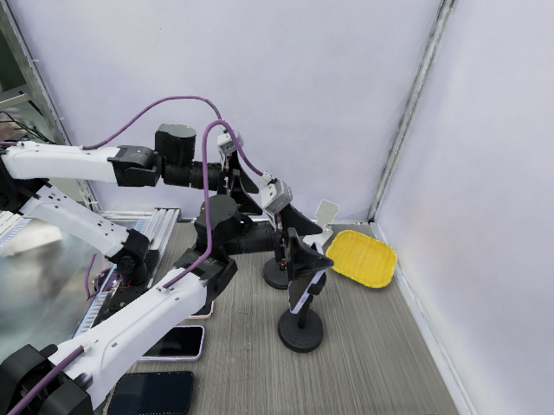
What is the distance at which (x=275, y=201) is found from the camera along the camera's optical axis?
41.1 centimetres

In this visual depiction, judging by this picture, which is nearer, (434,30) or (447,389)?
(447,389)

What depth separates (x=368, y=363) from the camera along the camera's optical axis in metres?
0.607

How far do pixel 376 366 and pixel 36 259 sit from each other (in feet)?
3.159

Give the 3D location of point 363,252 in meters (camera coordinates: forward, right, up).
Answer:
(0.872, 0.284, -0.148)

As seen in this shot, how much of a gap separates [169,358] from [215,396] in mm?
129

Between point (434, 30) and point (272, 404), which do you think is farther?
point (434, 30)

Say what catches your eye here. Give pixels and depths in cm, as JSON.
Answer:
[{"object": "wicker tray", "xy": [369, 266], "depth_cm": 82.7}]

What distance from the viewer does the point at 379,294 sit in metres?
0.753

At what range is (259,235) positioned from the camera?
45.9 centimetres

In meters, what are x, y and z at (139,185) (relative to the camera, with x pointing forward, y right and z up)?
(0.524, -0.269, 0.043)

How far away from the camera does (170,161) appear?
0.513 metres

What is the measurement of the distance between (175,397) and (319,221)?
589mm

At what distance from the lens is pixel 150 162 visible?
521 millimetres

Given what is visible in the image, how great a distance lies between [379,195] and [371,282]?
329 mm

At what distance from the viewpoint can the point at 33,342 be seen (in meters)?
0.600

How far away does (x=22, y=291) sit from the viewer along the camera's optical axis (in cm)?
69.6

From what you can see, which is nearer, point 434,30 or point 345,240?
point 434,30
